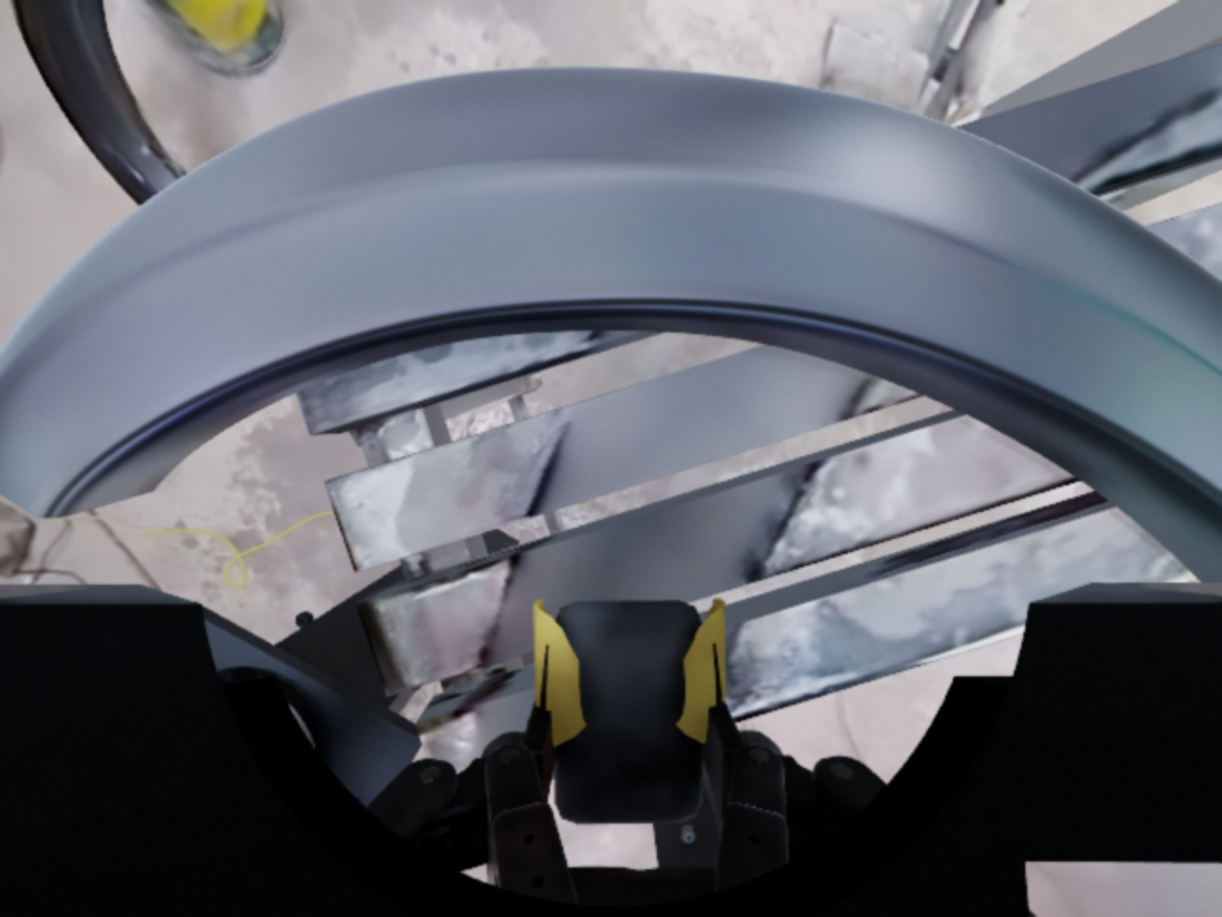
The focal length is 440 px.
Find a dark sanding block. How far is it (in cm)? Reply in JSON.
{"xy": [640, 698], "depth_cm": 14.1}
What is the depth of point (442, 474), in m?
0.23
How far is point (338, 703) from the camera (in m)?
0.38
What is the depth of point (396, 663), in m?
0.24
